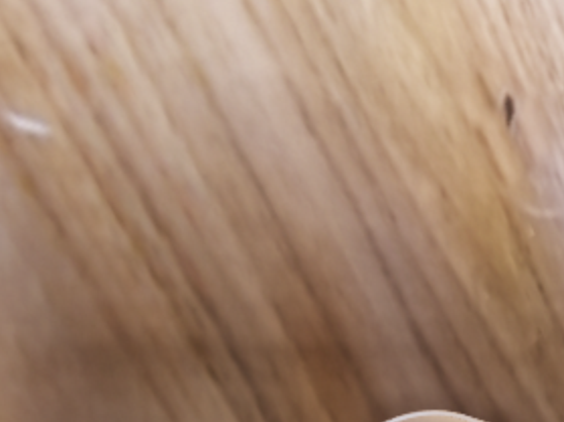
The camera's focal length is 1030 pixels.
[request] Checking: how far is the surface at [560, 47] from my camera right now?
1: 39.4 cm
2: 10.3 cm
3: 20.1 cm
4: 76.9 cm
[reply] 3
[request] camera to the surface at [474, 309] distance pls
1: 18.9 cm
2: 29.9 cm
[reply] 1
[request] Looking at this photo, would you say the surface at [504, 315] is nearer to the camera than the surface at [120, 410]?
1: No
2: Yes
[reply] 1
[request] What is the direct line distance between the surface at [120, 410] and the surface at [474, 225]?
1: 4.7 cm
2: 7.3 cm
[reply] 2
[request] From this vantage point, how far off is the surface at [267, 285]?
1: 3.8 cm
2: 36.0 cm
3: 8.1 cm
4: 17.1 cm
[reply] 4
